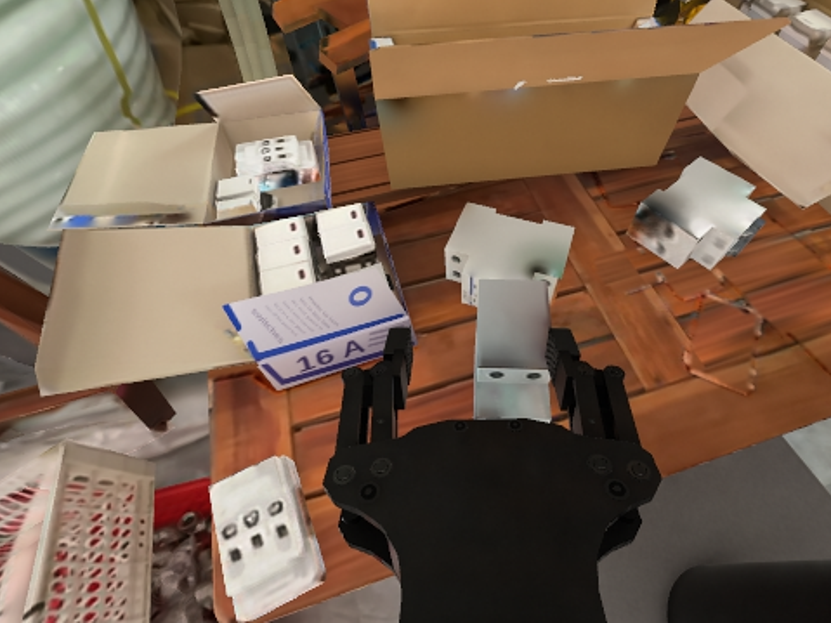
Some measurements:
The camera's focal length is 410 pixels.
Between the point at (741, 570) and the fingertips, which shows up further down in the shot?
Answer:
the point at (741, 570)
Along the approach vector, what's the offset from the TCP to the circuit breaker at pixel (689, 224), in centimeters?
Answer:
17.2 centimeters
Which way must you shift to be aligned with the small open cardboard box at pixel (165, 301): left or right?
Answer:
left
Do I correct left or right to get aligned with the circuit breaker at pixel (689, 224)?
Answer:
right
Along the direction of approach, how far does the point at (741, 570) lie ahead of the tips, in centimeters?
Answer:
4.1 centimeters
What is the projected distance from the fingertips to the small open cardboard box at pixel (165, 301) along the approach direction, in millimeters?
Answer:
85 millimeters
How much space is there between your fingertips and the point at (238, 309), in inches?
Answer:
5.6 inches
